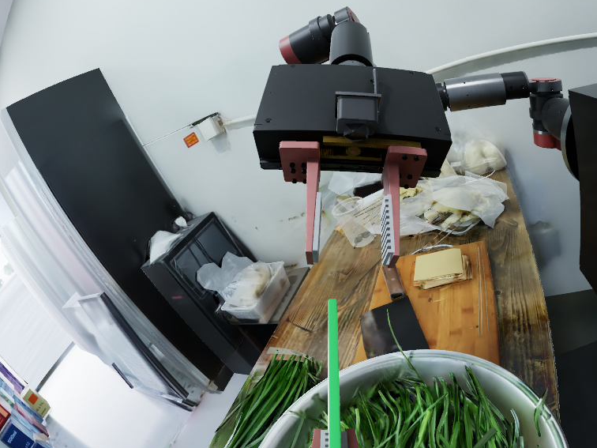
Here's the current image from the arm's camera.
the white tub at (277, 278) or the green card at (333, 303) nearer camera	green card
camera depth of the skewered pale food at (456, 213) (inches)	28.6
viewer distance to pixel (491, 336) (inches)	16.2
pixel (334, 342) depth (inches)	4.9
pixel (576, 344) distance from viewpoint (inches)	32.5
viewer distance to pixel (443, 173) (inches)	35.9
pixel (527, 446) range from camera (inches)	8.8
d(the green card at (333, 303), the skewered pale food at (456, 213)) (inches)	27.5
